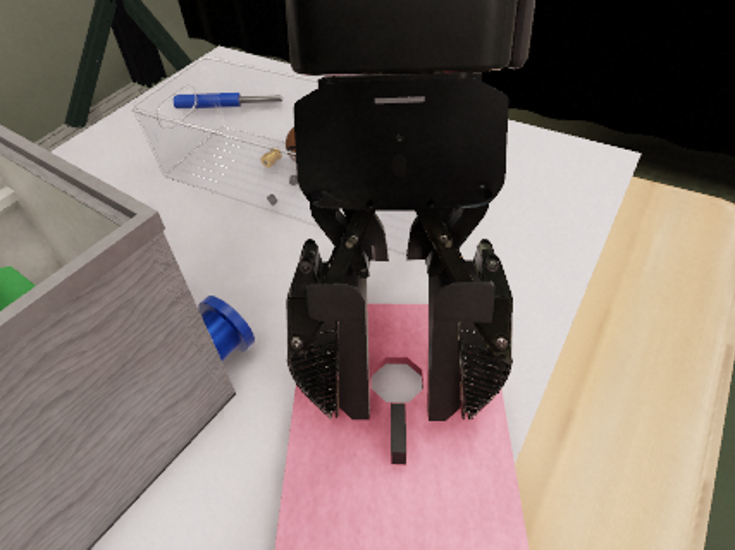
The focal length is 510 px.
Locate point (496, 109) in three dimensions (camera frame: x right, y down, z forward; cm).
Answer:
(4.7, -6.0, 18.7)

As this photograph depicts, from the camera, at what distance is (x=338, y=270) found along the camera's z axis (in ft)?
0.75

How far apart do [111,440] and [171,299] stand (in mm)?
73

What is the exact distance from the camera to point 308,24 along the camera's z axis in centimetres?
9.0

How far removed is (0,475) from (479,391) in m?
0.21

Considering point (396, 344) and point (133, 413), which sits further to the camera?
point (396, 344)

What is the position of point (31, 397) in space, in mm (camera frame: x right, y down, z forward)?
(-127, 46, 188)

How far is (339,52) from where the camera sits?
92 mm

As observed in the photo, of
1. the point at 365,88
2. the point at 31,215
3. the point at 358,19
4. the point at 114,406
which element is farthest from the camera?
the point at 31,215

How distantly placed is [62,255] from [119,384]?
12.7 centimetres

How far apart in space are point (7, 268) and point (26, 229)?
2.50 inches

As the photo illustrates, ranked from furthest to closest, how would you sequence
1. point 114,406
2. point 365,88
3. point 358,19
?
1. point 114,406
2. point 365,88
3. point 358,19

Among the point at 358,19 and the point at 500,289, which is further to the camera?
the point at 500,289

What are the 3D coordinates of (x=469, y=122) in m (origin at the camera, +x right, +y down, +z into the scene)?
(0.037, -0.056, 0.189)

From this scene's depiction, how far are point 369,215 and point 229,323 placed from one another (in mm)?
131

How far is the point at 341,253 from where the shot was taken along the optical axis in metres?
0.23

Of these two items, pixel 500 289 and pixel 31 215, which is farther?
pixel 31 215

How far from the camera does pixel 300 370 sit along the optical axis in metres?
0.26

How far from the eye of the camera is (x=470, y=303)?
9.17 inches

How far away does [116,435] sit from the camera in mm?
236

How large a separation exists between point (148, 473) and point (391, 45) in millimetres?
262

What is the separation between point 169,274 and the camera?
22.2 centimetres

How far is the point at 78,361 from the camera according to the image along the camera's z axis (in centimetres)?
19.9
